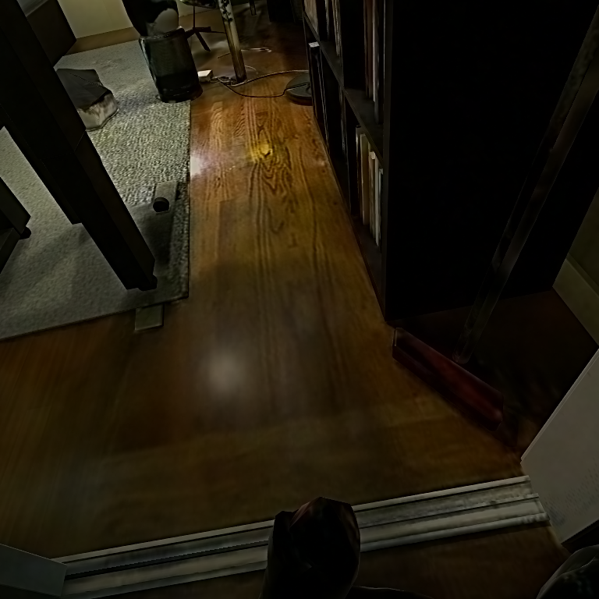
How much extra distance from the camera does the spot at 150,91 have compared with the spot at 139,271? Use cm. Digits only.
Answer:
113.6
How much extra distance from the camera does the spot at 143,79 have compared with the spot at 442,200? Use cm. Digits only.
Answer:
159.8
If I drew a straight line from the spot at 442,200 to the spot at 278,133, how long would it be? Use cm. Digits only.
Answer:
112.1
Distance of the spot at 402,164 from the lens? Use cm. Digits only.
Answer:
64.8
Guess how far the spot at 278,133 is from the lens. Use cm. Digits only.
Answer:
165.2
